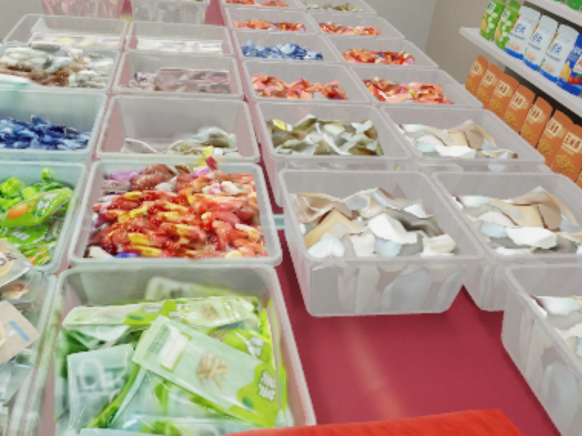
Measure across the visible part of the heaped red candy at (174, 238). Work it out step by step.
Real size ≈ 8.5 cm
Edge pixels: (147, 238), (207, 238)
Size in pixels = 207 - 147 = 60 px
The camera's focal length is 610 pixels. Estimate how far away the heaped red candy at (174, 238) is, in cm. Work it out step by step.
Depth = focal length * real size / size in pixels = 610 * 8.5 / 60 = 86.4 cm
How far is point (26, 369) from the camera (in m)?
0.63
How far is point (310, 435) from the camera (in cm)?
55.8
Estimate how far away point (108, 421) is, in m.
0.65
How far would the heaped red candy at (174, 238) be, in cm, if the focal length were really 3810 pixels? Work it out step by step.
Depth = focal length * real size / size in pixels = 3810 * 8.5 / 60 = 539.8 cm
